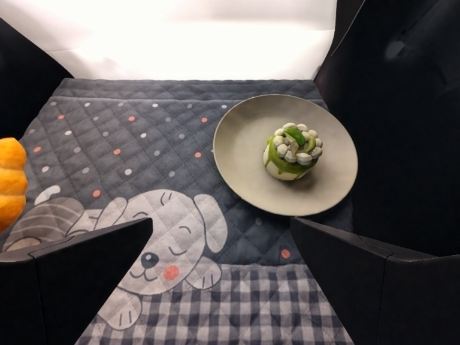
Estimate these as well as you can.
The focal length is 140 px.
The lateral move that lines the hand up with the green cake is 2.9 in right.
Before approaching pixel (x=335, y=184), the arm must first move 5.7 in right and 0.4 in up.
In this image, pixel (x=99, y=184) sits on the gripper's left.
The lateral move that lines the hand up with pixel (x=91, y=177) is 7.8 in left.
Along the tool axis, pixel (x=91, y=177) sits beyond the tool tip by 4.8 in.
